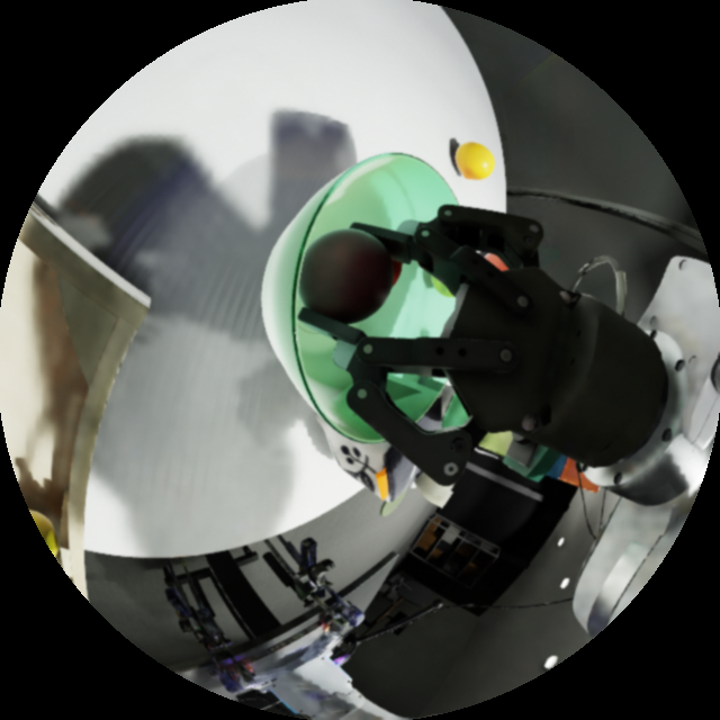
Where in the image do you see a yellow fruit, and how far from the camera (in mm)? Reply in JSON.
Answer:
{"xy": [471, 153], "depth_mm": 227}

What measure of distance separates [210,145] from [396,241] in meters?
0.123

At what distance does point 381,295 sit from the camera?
11.8cm

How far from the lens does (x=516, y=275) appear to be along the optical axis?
0.318 feet

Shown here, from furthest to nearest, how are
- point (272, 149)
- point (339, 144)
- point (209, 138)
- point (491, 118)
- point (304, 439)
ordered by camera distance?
point (491, 118), point (304, 439), point (339, 144), point (272, 149), point (209, 138)

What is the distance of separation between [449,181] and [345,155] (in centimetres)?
19.0

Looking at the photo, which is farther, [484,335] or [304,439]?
[304,439]

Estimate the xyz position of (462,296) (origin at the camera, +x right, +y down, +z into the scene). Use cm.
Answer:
(4.6, -2.9, 10.4)

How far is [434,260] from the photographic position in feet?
0.374

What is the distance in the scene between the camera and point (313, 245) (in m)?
0.113

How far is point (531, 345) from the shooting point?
90 mm

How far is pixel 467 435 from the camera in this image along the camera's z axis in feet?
0.290

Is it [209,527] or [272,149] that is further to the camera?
[209,527]

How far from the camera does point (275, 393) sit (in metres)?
0.173

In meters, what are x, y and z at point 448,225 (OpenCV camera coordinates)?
(0.046, -0.070, 0.112)

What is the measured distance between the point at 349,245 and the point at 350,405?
0.233 ft

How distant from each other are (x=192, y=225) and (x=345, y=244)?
0.283ft

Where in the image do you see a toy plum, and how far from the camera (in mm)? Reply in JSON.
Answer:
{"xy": [359, 282], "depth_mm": 108}

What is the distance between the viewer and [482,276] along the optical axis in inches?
3.73
